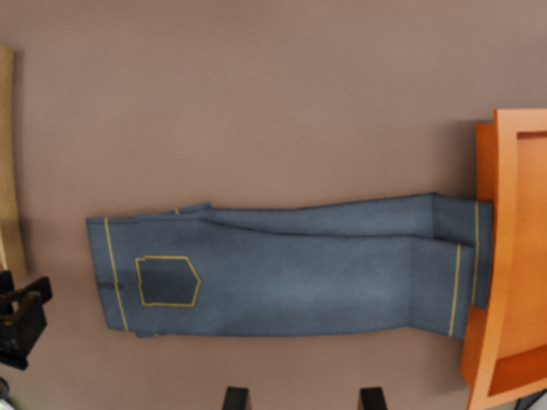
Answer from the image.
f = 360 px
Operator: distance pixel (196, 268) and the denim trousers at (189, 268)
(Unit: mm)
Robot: 8 millimetres.
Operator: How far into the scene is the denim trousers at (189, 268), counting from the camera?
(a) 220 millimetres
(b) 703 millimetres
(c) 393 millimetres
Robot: (c)
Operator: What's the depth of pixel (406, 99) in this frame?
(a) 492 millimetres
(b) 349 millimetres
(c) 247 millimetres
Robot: (b)
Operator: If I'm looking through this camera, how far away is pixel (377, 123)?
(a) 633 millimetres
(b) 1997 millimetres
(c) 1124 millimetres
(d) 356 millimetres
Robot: (d)
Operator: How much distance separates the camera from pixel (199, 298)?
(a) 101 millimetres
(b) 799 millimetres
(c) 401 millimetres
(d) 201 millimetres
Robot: (c)
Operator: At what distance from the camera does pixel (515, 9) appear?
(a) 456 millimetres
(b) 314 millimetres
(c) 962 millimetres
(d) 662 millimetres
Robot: (b)
